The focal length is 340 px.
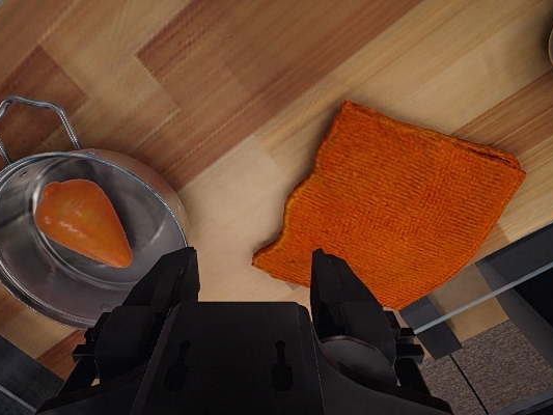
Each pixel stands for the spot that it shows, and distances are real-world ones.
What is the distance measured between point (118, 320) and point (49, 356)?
0.607 ft

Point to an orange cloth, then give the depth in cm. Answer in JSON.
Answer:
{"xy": [405, 243], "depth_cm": 18.0}

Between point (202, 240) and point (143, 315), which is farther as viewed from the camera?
point (202, 240)

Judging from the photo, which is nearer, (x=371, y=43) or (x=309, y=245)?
(x=371, y=43)

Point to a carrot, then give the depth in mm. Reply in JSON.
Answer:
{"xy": [88, 234], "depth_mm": 158}

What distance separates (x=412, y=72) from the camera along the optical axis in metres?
0.158

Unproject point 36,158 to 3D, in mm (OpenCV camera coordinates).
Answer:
(-102, -21, 145)

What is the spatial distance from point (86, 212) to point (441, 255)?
178mm

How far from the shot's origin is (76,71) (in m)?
0.155

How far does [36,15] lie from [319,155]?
0.137 meters

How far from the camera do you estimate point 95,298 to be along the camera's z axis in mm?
195

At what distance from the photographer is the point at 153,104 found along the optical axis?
0.162 metres

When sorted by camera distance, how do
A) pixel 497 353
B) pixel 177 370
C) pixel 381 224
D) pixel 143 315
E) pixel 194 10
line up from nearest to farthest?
pixel 177 370 < pixel 143 315 < pixel 194 10 < pixel 381 224 < pixel 497 353

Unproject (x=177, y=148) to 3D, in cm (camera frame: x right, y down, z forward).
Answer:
(-4.9, -2.9, 17.1)

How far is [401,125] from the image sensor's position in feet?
0.527

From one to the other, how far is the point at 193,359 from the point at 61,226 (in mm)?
127

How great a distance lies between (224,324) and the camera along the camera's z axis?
0.206ft

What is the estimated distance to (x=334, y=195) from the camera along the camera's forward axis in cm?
17.2

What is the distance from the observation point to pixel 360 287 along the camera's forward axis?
0.370ft
